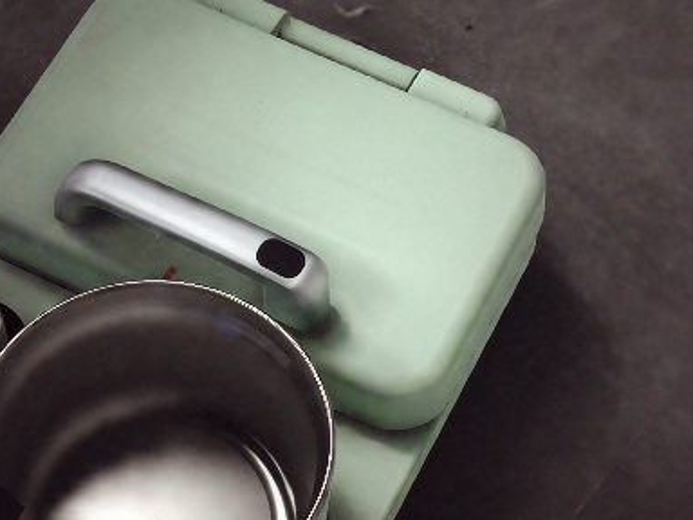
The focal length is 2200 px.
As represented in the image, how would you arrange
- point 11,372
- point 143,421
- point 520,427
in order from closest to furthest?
1. point 11,372
2. point 143,421
3. point 520,427

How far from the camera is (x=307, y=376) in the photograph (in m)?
0.971

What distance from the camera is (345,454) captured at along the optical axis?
103.9 centimetres

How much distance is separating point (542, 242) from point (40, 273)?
27.2 cm

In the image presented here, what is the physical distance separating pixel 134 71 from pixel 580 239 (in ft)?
0.840

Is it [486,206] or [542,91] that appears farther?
[542,91]

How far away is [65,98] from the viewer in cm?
109.6

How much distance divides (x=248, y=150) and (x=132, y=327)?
0.128 m

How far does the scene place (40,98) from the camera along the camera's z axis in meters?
1.095

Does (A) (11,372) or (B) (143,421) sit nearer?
(A) (11,372)

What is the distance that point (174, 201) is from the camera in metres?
1.023

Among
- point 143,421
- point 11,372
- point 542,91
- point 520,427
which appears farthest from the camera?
point 542,91

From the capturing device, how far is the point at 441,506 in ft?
3.574

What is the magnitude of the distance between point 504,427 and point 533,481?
33 millimetres

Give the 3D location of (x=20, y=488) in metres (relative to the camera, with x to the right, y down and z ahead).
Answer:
(-0.151, 0.106, 1.022)

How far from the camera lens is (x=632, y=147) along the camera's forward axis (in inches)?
47.58

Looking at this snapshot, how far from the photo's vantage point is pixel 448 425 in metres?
1.113

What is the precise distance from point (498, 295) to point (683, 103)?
217 mm

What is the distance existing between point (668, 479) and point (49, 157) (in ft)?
1.141

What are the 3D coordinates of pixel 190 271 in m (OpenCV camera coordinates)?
(-0.074, 0.006, 1.047)

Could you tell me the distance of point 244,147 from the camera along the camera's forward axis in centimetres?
108.7

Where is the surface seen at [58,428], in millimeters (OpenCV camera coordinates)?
(-136, 80, 1038)

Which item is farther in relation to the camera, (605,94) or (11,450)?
(605,94)
